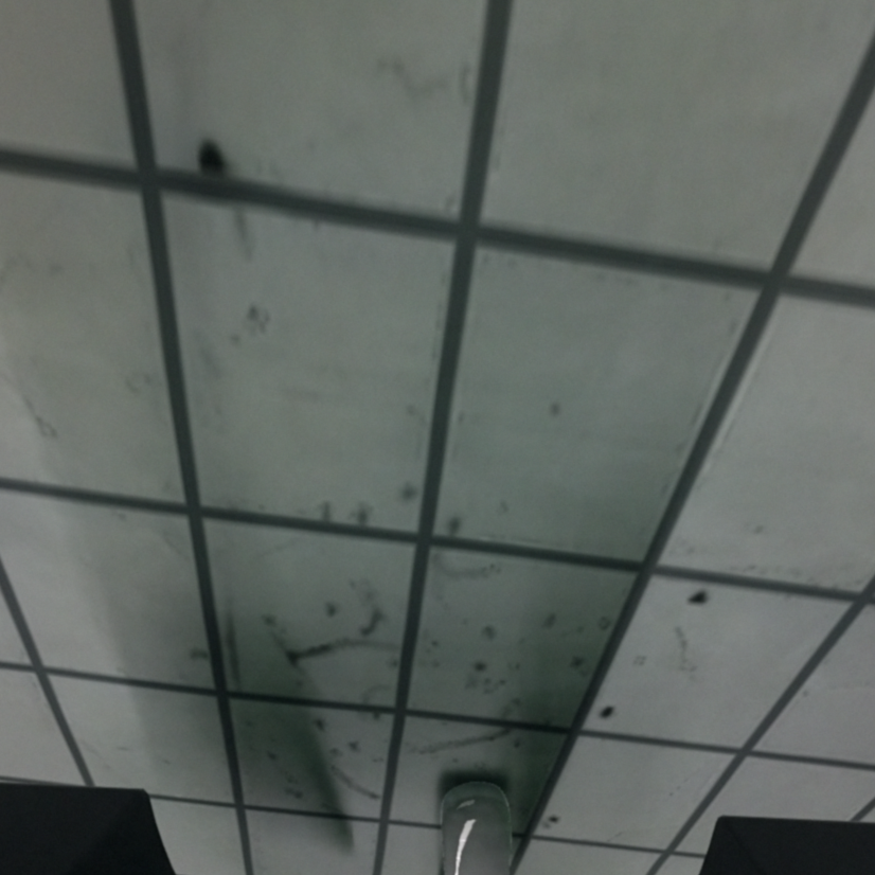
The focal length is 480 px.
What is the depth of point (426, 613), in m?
0.093
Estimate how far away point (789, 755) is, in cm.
11.1
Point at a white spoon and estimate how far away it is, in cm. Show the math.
Pixel: (481, 811)
Edge pixels: (443, 852), (510, 852)
Span in pixels = 510 - 443 = 67 px
Real span ~ 1.6 cm
Depth = focal length * real span / span in pixels = 480 * 1.6 / 67 = 11.5 cm
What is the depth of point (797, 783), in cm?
11.6
